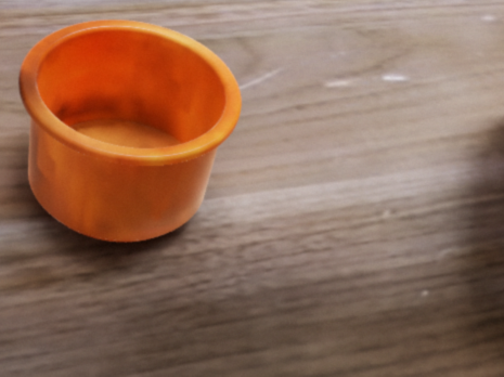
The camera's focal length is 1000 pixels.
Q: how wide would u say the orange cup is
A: 5.4 cm
